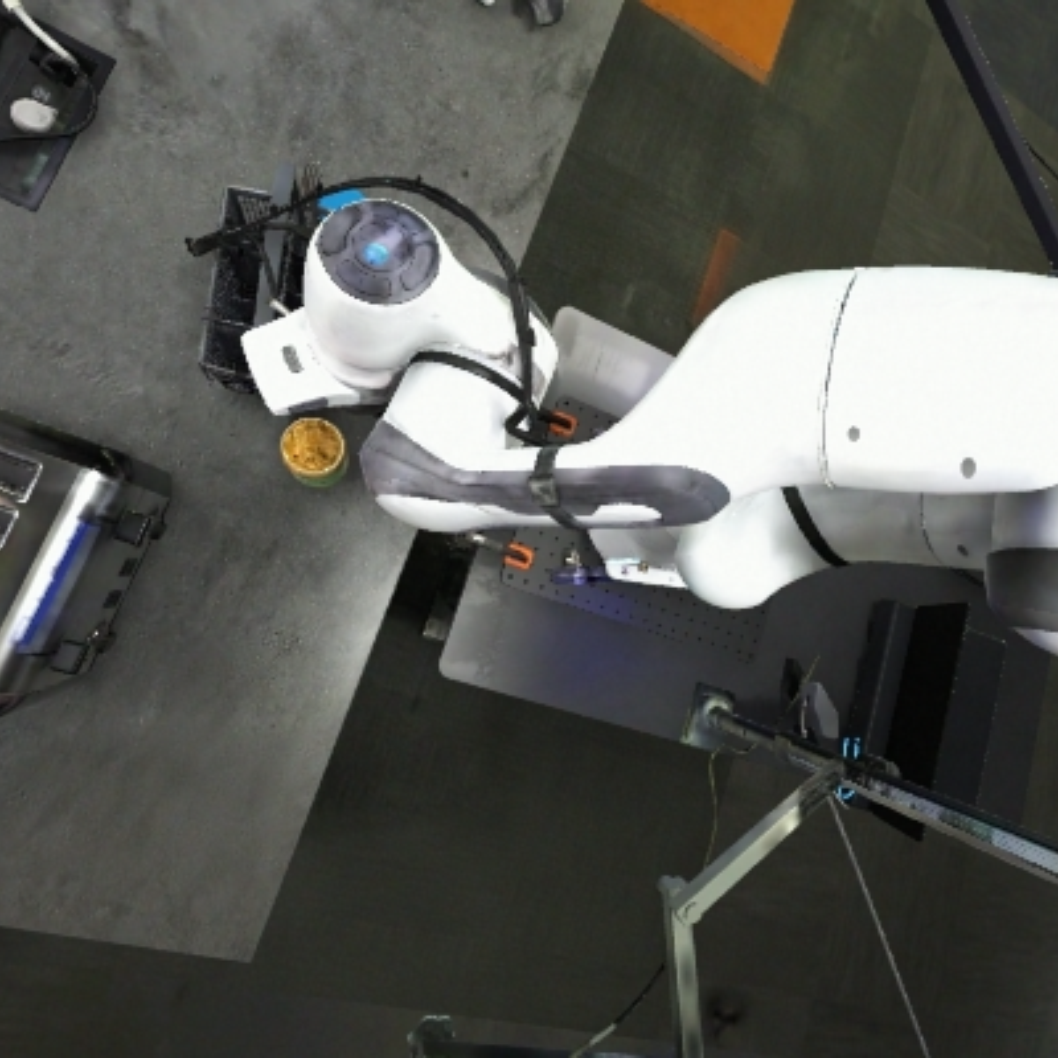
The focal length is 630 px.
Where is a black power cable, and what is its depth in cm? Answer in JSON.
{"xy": [51, 64], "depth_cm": 77.7}
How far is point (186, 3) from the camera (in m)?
0.83
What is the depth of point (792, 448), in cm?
30.6
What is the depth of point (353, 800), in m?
1.73
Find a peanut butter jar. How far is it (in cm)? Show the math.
Pixel: (321, 453)
Endpoints: (289, 426), (342, 478)
Size in the image = sqrt((342 - 289)^2 + (478 - 426)^2) = 74 px
Physical size ≈ 8.7 cm
Distance = focal length * physical size / size in the image = 630 * 8.7 / 74 = 74.1 cm
